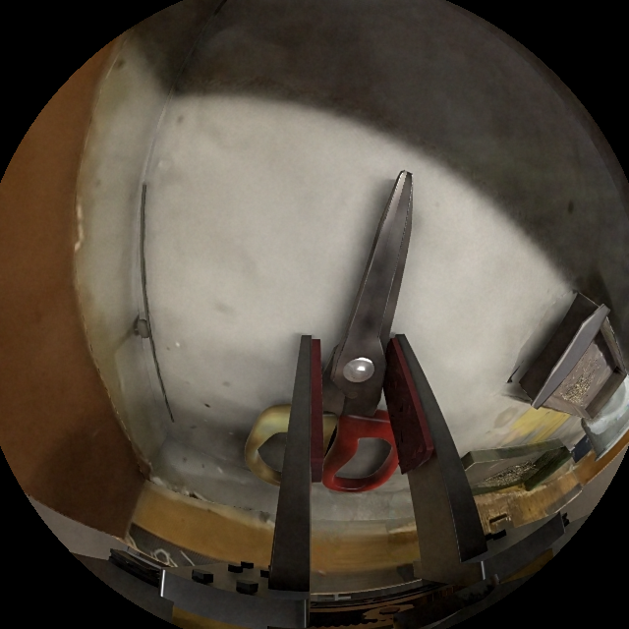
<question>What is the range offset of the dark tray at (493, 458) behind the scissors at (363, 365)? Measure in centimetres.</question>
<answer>4.7cm</answer>
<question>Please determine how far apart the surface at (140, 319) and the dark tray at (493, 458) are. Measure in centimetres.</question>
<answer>25.3cm</answer>
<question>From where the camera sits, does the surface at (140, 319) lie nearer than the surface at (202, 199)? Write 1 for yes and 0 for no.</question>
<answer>0</answer>
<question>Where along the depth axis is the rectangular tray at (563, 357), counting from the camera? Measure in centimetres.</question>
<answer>6.2cm</answer>
